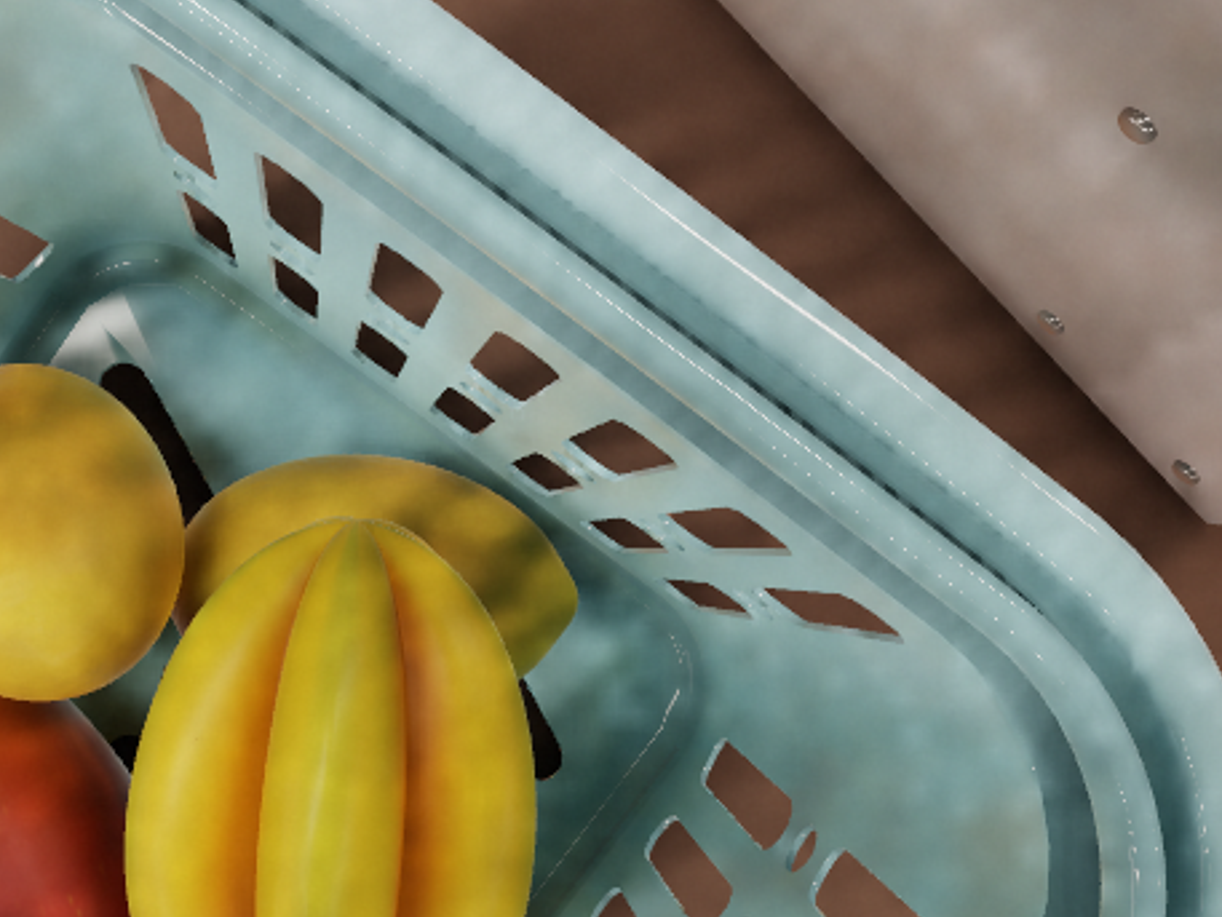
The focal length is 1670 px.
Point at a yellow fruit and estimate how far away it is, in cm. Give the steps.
Location: (378, 880)
Edges: (129, 808), (536, 808)
Apparent size = 536 - 129 = 407 px
True size ~ 6.9 cm
Depth = focal length * true size / apparent size = 1670 * 6.9 / 407 = 28.3 cm
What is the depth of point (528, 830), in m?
0.284
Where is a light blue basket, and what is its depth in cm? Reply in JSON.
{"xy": [1022, 656], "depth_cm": 18.9}
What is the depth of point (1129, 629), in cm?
18.8
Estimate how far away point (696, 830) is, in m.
0.335
